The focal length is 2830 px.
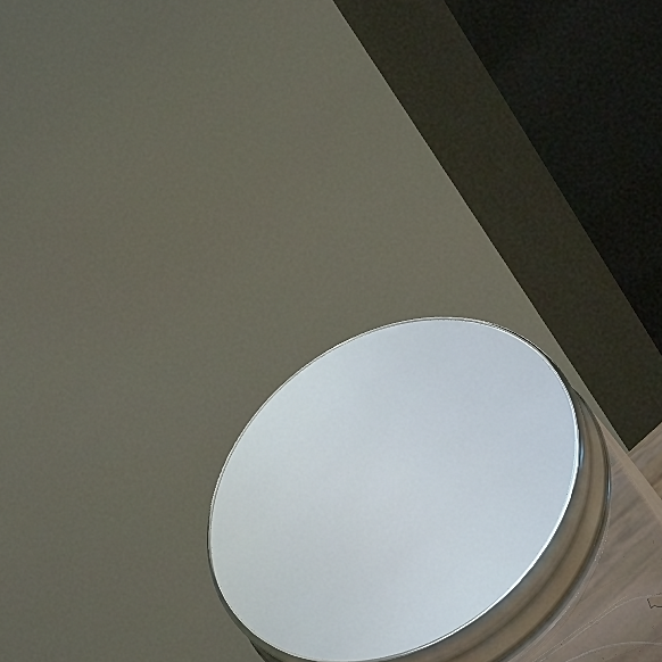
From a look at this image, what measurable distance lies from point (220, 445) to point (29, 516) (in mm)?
153

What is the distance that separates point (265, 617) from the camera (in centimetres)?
55.9

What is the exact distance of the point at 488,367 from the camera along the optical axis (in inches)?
22.48

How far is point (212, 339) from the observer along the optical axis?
6.692 feet

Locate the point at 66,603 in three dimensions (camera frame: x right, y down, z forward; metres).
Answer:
(-0.183, 0.188, 1.955)

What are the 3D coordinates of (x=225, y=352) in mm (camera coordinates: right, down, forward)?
(-75, 15, 2027)

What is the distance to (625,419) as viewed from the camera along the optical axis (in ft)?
4.102

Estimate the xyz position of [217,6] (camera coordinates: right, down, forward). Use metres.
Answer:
(-0.090, -0.258, 2.247)

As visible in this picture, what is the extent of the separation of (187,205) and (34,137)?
7.31 inches

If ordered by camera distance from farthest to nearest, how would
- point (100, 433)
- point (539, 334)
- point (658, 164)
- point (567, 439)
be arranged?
point (100, 433)
point (539, 334)
point (658, 164)
point (567, 439)

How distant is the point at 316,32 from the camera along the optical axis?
7.150ft

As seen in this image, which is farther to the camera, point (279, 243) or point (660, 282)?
point (279, 243)

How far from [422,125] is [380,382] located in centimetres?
54.7

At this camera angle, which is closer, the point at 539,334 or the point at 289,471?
the point at 289,471

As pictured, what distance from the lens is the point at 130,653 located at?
1905mm

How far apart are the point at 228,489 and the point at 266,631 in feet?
0.124

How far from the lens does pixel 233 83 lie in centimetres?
218.7

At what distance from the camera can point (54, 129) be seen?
2248 millimetres

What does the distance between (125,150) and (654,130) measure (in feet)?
4.029

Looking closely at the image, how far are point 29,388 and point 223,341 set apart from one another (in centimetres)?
16.1

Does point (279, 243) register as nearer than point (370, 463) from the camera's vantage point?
No

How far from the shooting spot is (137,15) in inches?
89.93

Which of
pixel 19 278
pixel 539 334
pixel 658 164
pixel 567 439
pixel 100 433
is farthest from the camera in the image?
pixel 19 278
